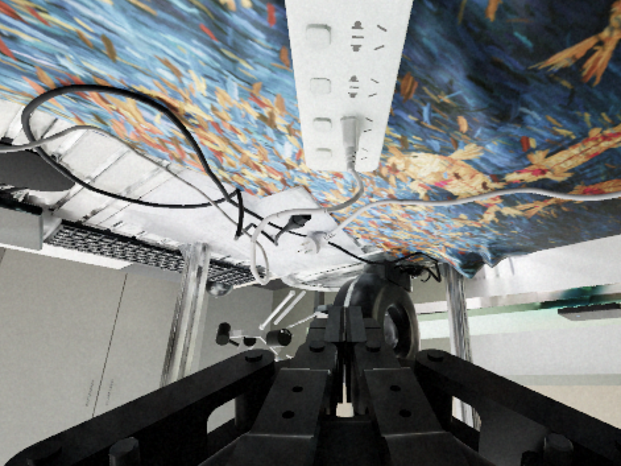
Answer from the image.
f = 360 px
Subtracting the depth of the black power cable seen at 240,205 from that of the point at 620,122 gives -14.9 centimeters.
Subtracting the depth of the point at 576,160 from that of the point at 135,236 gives 31.6 centimeters.
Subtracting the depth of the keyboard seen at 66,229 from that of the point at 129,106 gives -28.0 centimeters.
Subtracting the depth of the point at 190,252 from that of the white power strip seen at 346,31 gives -44.6 centimeters.
